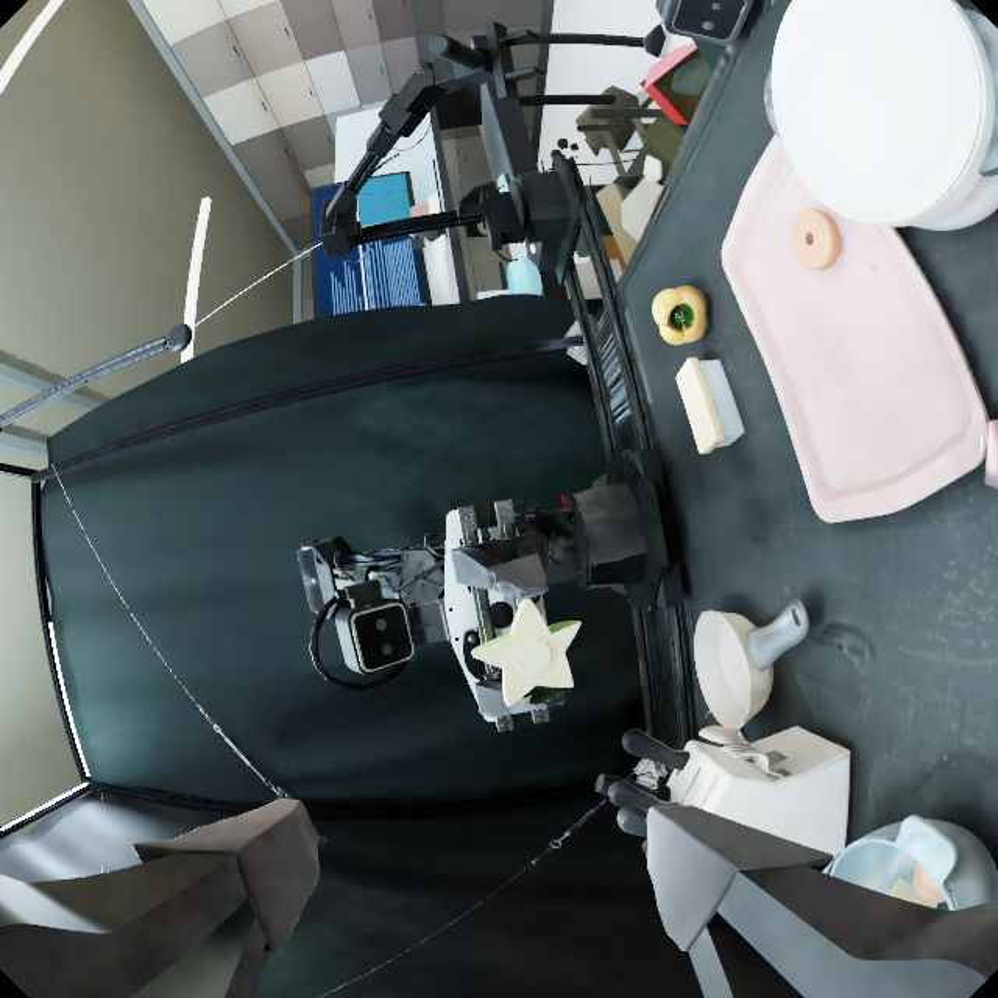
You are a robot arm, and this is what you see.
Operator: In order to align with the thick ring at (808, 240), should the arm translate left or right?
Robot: right
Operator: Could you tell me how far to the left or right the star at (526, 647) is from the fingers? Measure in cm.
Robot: right: 1.5
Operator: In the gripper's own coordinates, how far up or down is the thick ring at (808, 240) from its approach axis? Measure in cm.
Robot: up: 22.4
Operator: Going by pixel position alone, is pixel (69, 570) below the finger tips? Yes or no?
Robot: no
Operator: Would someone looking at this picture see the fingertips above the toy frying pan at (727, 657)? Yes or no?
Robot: no
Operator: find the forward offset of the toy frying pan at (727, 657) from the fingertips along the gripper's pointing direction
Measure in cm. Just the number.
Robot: 34.8
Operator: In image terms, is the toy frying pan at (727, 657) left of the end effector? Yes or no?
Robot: no
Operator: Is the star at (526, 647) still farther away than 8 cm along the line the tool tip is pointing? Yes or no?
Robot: yes
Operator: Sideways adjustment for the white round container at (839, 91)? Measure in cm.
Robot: right: 14.2
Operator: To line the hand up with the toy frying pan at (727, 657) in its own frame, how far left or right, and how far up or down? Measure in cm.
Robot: right: 23.3, then down: 6.5
